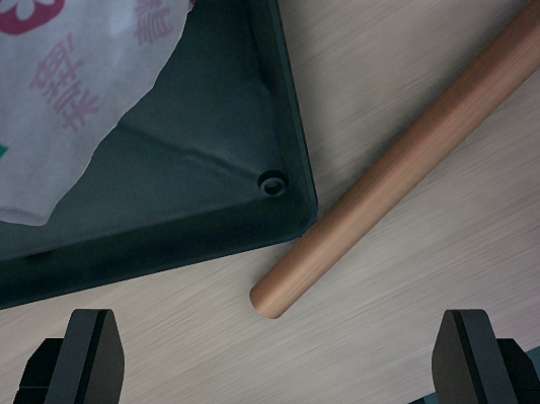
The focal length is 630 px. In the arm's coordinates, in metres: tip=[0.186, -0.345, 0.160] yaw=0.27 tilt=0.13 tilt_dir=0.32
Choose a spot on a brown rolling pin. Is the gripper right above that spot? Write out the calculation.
Brown rolling pin: at (498, 79)
Going straight down, the gripper lands at: (219, 2)
Error right in the picture ≈ 0.118 m
Error up in the picture ≈ -0.034 m
Picture right, in the arm's axes = (cos(yaw), sin(yaw)) = (cos(0.27), sin(0.27)) = (0.964, 0.267)
Picture up, in the arm's axes = (-sin(yaw), cos(yaw)) = (-0.267, 0.964)
Move = error right × picture right + error up × picture up = 0.118 × (0.964, 0.267) + (-0.034) × (-0.267, 0.964) = (0.123, -0.001) m
Target = tip + move = (0.186, -0.345) + (0.123, -0.001) = (0.309, -0.346) m
Distance to move = √(0.123² + (-0.001)²) = 0.123 m
Lined up (within 0.02 m)? 0.123 ≥ 0.02, so no
